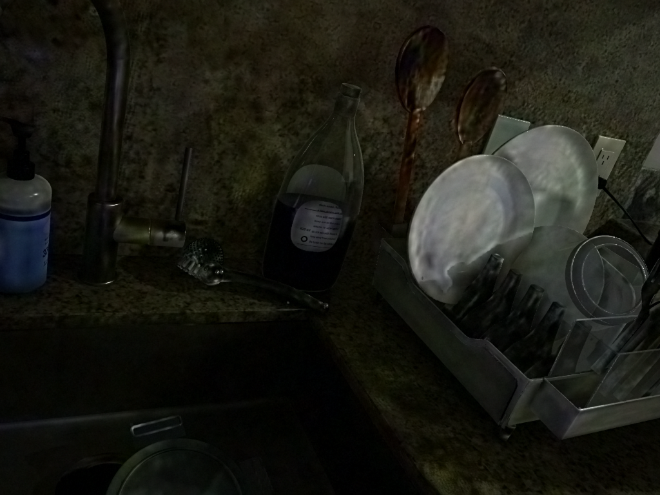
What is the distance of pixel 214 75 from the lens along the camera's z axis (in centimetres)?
69.4

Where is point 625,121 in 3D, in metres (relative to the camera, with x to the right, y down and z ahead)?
(0.518, -0.221, 1.022)

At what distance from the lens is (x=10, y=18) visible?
1.916 feet

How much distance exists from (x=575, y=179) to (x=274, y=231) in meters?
0.455

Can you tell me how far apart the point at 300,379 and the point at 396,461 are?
0.233 metres

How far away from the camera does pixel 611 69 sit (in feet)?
3.111

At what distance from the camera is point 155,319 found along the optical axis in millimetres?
676

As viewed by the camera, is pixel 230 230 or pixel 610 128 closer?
pixel 230 230

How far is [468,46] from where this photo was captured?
81.7 cm

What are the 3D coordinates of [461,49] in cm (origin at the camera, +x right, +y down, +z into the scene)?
(18.4, -27.6, 81.5)

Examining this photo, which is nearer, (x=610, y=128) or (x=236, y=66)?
(x=236, y=66)

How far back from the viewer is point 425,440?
59.8cm

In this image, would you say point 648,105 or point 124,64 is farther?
point 648,105

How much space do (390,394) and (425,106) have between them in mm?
366

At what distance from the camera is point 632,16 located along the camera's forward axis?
910 mm

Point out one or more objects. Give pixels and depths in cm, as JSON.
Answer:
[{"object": "wooden spoon", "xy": [471, 125], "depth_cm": 79.0}, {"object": "faucet", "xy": [98, 249], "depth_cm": 66.7}, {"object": "dish brush", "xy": [200, 251], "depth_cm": 71.8}, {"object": "white plate", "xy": [481, 217], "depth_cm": 76.6}]

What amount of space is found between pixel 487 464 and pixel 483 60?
552mm

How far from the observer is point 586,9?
868mm
